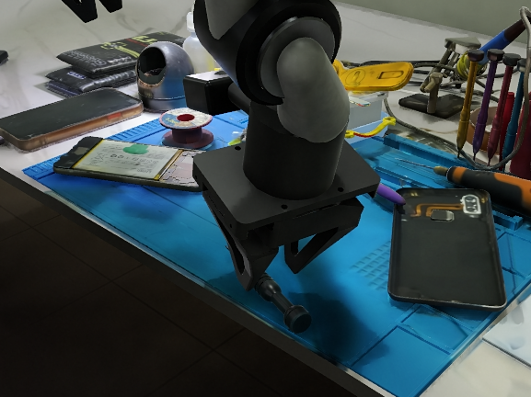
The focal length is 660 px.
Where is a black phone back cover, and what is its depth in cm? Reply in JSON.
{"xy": [423, 259], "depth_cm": 52.3}
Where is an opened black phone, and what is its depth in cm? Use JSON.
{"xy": [139, 167], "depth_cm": 64.1}
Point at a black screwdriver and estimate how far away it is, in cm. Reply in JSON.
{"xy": [271, 291], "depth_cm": 47.4}
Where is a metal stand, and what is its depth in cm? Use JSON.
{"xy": [454, 107], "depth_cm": 77.2}
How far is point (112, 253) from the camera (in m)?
1.76
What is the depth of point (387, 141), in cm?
70.1
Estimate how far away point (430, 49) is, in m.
0.98
